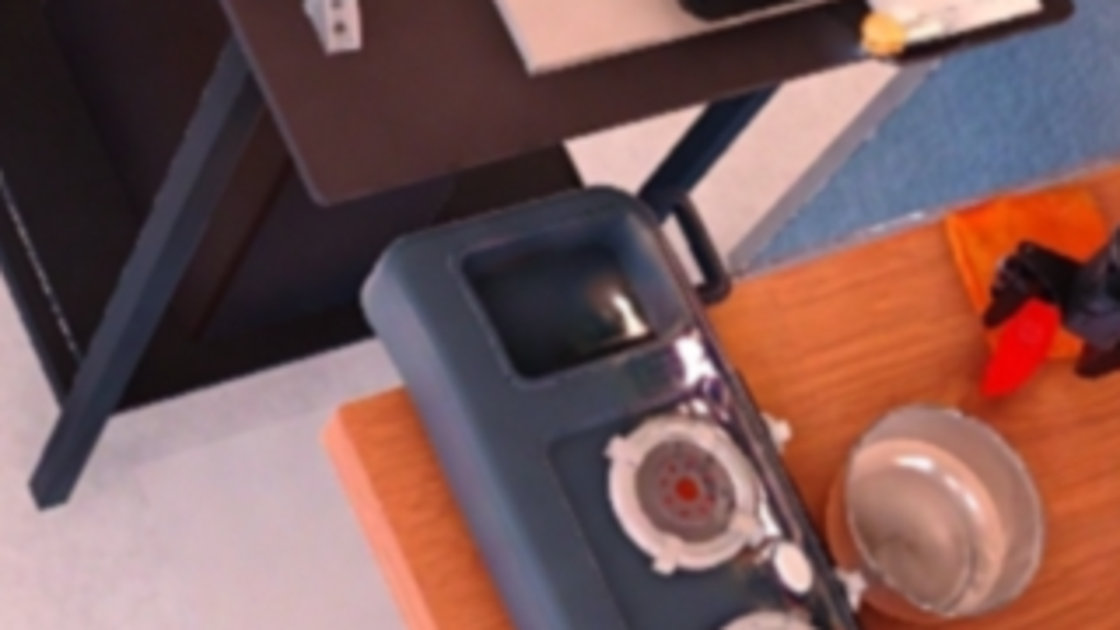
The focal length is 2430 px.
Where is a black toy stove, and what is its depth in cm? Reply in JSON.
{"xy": [600, 344], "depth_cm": 127.5}
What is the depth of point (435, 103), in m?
1.32
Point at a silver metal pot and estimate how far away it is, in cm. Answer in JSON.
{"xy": [932, 470], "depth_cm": 133.0}
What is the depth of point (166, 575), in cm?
193.9
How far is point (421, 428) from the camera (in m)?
1.24
